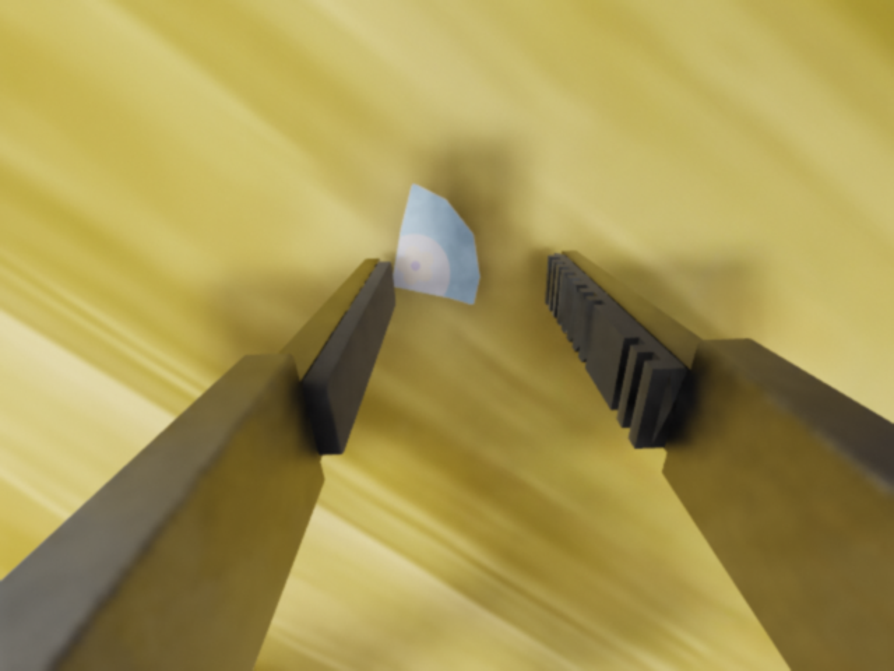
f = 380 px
1. Would a move to the left bring the gripper in line with the surface at (428,211)? Return a boolean.
true
2. side-to-side offset of the surface at (439,242) from fingertips
Use cm.
0.8 left
3. how far do the fingers have to go forward to get to the surface at (453,292)
Use cm.
1.9
4. If the end effector travels 4 cm straight along where it's pointed, does it stop short of the surface at (439,242)? Return a boolean.
false
5. Aligning with the surface at (453,292). Lateral correction? Vertical correction? Use cm.
0.4 left, 1.0 down
6. how far ahead of the gripper tips is the surface at (428,211) along its axis
Use cm.
2.5
